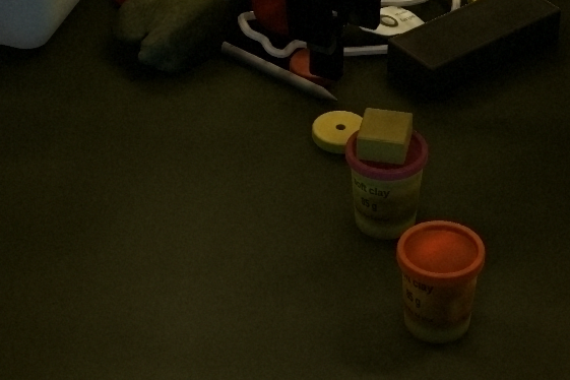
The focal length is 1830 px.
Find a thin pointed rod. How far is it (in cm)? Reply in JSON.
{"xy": [257, 62], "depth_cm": 130.5}
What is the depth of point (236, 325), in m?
1.090
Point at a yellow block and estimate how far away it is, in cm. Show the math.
Position in the image: (378, 132)
Opposite edges: (358, 132), (410, 139)
Apparent span = √((410 − 358)² + (139 − 132)²) = 52 px
True span ≈ 3.3 cm
Depth = focal length × true span / apparent span = 1830 × 3.3 / 52 = 116.1 cm
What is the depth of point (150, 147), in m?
1.234
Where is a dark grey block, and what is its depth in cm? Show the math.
Position in the image: (424, 53)
Opposite edges: (395, 76), (554, 5)
Apparent span = √((554 − 395)² + (76 − 5)²) = 174 px
True span ≈ 13.2 cm
Depth = focal length × true span / apparent span = 1830 × 13.2 / 174 = 138.8 cm
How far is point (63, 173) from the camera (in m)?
1.210
